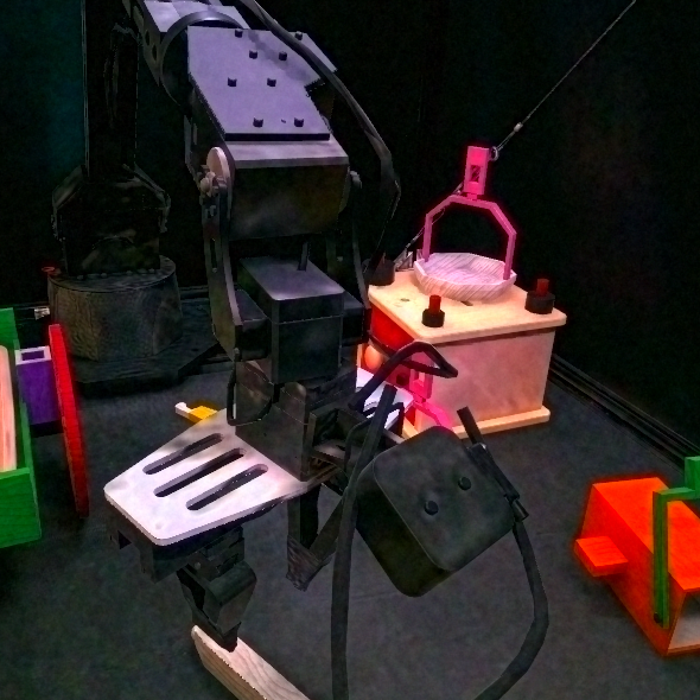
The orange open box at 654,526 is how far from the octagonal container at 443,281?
29.7 cm
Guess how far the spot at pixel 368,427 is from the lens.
27.0 cm
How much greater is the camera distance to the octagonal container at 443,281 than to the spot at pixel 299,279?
38.0 cm
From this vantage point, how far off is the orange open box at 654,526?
42.6 cm
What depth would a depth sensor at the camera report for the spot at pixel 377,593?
47.1 cm
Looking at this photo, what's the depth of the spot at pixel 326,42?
84.1 cm
